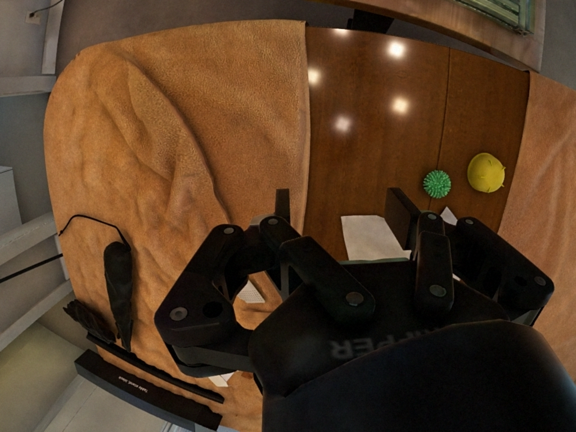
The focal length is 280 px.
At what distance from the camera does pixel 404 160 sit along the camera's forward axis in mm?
374

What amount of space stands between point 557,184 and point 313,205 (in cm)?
43.2

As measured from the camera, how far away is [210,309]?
75 mm

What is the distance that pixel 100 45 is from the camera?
36.2 centimetres

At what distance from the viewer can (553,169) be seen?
1.047 feet

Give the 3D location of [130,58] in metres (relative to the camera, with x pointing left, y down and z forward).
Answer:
(0.255, -0.255, 0.362)

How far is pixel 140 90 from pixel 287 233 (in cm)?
38.4

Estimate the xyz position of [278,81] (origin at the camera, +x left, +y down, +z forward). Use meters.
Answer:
(0.013, -0.182, 0.354)

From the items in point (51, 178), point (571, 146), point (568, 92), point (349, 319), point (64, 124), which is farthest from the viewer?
point (51, 178)

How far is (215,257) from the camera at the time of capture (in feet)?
0.320

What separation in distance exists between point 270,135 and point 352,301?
0.335m

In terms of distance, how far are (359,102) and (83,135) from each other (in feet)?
1.593

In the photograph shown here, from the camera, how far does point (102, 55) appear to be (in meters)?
0.360

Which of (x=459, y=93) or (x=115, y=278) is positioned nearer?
(x=459, y=93)

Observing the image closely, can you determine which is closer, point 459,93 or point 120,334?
point 459,93

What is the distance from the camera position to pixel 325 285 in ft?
0.256

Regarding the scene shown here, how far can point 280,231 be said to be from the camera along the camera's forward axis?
113mm
